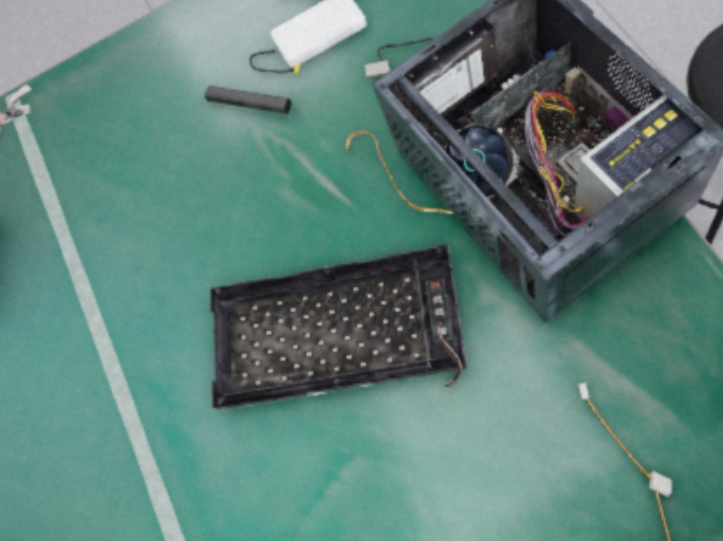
The span of the dark computer case near (582,209) from edge to edge is 38.6 cm.
